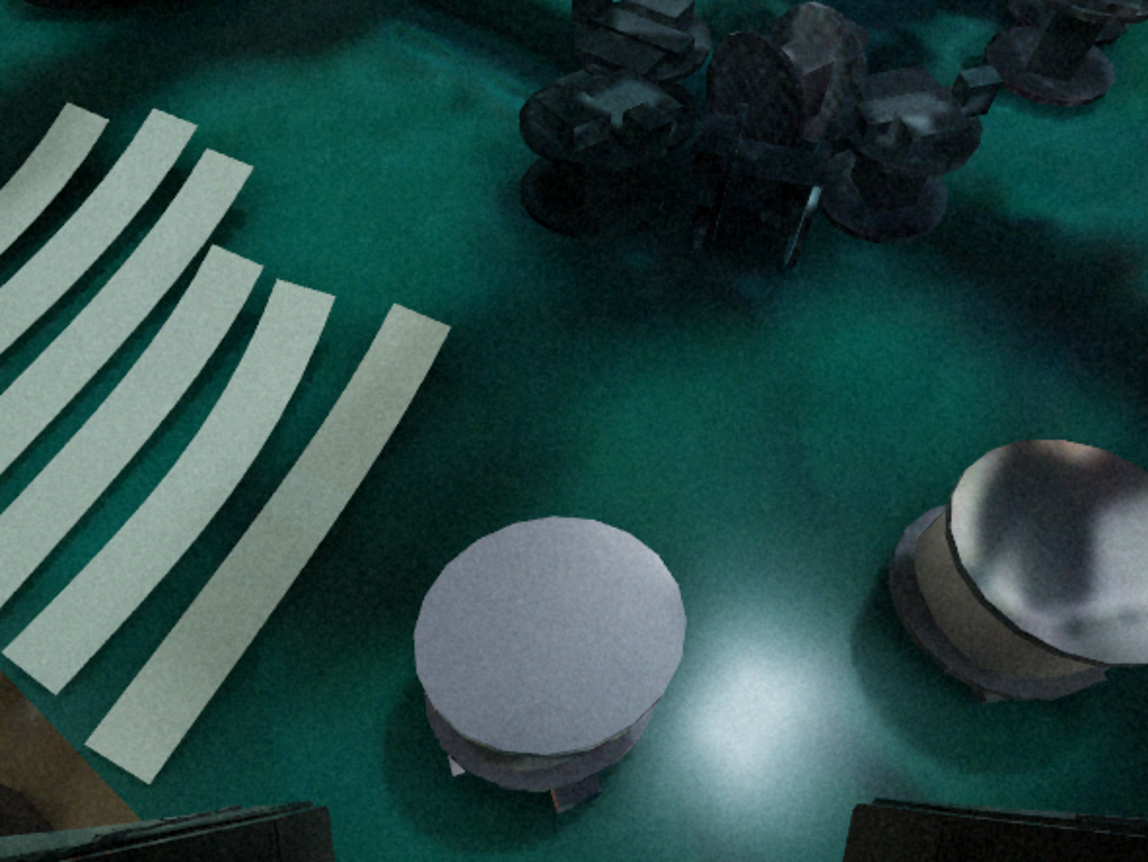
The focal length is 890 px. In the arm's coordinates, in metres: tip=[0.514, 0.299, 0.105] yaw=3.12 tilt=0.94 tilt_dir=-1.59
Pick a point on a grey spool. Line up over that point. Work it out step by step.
Grey spool: pixel (571, 643)
Going straight down, the gripper lands at: (569, 857)
Gap right in the picture ≈ 0.001 m
Gap up in the picture ≈ 0.022 m
Picture right, in the arm's axes = (cos(yaw), sin(yaw)) = (cos(3.12), sin(3.12)) = (-1.000, 0.022)
Picture up, in the arm's axes = (-sin(yaw), cos(yaw)) = (-0.022, -1.000)
Move = gap right * picture right + gap up * picture up = 0.001 * (-1.000, 0.022) + 0.022 * (-0.022, -1.000) = (-0.001, -0.022) m
New position = tip + move = (0.514, 0.299) + (-0.001, -0.022) = (0.513, 0.277) m
Length of the move = sqrt((-0.001)^2 + (-0.022)^2) = 0.022 m
Lined up to begin with (within 0.02 m)? 0.022 >= 0.02, so no
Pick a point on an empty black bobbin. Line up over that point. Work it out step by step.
Empty black bobbin: pixel (728, 172)
Going straight down, the gripper lands at: (569, 857)
Gap right in the picture ≈ 0.032 m
Gap up in the picture ≈ 0.113 m
Picture right, in the arm's axes = (cos(yaw), sin(yaw)) = (cos(3.12), sin(3.12)) = (-1.000, 0.022)
Picture up, in the arm's axes = (-sin(yaw), cos(yaw)) = (-0.022, -1.000)
Move = gap right * picture right + gap up * picture up = 0.032 * (-1.000, 0.022) + 0.113 * (-0.022, -1.000) = (-0.034, -0.112) m
New position = tip + move = (0.514, 0.299) + (-0.034, -0.112) = (0.480, 0.187) m
Length of the move = sqrt((-0.034)^2 + (-0.112)^2) = 0.117 m
Lined up to begin with (within 0.02 m)? 0.117 >= 0.02, so no
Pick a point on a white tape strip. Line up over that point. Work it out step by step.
White tape strip: pixel (191, 502)
Going straight down, the gripper lands at: (569, 857)
Gap right in the picture ≈ -0.063 m
Gap up in the picture ≈ 0.055 m
Picture right, in the arm's axes = (cos(yaw), sin(yaw)) = (cos(3.12), sin(3.12)) = (-1.000, 0.022)
Picture up, in the arm's axes = (-sin(yaw), cos(yaw)) = (-0.022, -1.000)
Move = gap right * picture right + gap up * picture up = -0.063 * (-1.000, 0.022) + 0.055 * (-0.022, -1.000) = (0.062, -0.056) m
New position = tip + move = (0.514, 0.299) + (0.062, -0.056) = (0.576, 0.243) m
Length of the move = sqrt(0.062^2 + (-0.056)^2) = 0.084 m
Lined up to begin with (within 0.02 m)? 0.084 >= 0.02, so no
